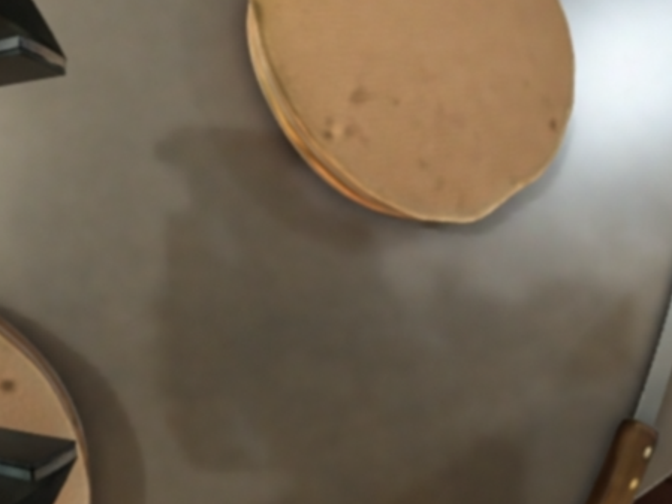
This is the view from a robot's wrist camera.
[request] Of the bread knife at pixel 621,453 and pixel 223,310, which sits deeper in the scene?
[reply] It's the bread knife at pixel 621,453.
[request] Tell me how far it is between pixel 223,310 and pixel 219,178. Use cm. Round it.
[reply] Close to 5 centimetres.
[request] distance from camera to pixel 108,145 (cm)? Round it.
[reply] 21 centimetres from the camera.
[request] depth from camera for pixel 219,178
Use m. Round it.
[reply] Looks like 0.23 metres.
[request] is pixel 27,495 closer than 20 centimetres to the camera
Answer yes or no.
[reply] yes
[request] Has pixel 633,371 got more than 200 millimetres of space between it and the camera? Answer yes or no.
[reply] yes
